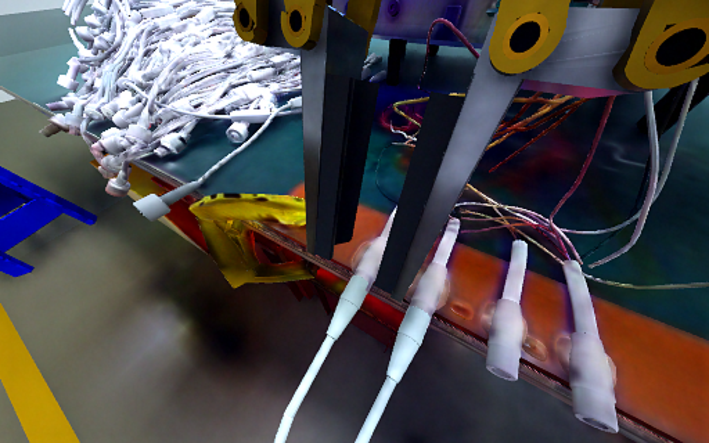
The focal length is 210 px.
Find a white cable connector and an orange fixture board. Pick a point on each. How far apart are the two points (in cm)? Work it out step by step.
White cable connector: pixel (342, 313), depth ≈ 11.1 cm
Orange fixture board: pixel (651, 368), depth ≈ 10.0 cm
Difference in the image plane ≈ 14.9 cm
Depth difference = 11.1 - 10.0 = 1.1 cm
Straight-line distance = √(difference in the image plane² + depth difference²) = √(14.9² + 1.1²) = 14.9 cm
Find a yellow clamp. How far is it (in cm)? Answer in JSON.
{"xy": [212, 222], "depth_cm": 16.7}
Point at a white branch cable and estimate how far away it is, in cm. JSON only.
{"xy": [316, 362], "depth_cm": 10.2}
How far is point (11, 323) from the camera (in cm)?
85.1
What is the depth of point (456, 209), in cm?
17.3
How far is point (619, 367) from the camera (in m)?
0.101
